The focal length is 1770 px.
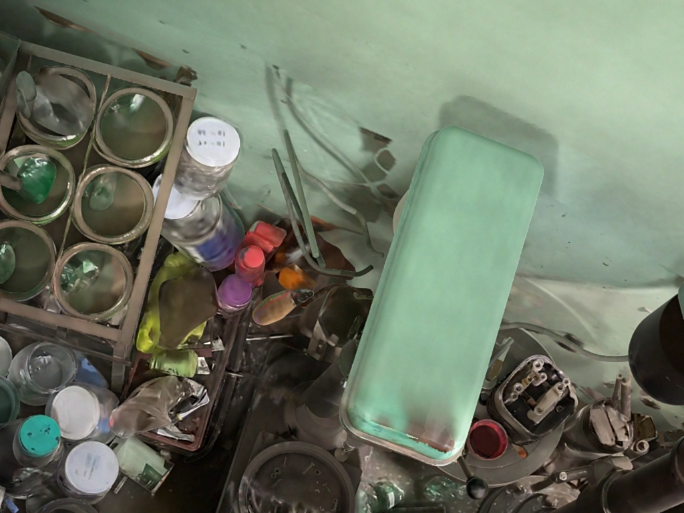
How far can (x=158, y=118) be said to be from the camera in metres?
2.885

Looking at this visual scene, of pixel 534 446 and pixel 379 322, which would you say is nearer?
pixel 379 322

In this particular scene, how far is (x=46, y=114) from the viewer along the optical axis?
2780 mm

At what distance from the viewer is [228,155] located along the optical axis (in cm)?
293.3

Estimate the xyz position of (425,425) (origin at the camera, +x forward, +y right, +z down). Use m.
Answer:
(2.328, 0.110, 0.223)

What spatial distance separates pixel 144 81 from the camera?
2.794 m

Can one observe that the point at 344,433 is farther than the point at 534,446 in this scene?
Yes

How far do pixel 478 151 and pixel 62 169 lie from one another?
0.742 m

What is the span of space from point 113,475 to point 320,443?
40.6 centimetres

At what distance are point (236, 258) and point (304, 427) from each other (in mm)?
343

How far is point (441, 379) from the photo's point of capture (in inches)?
92.62

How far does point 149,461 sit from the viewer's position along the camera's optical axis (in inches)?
123.00

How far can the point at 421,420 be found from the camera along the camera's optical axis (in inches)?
91.70

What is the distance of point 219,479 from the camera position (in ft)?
10.554

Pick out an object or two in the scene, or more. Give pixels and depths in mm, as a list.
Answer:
- mint-green drill press cover (402,369): 2343 mm

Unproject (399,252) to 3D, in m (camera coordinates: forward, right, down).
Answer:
(2.409, 0.079, -0.005)

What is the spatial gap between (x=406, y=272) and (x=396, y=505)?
1004mm

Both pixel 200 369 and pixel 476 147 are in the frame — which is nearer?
pixel 476 147
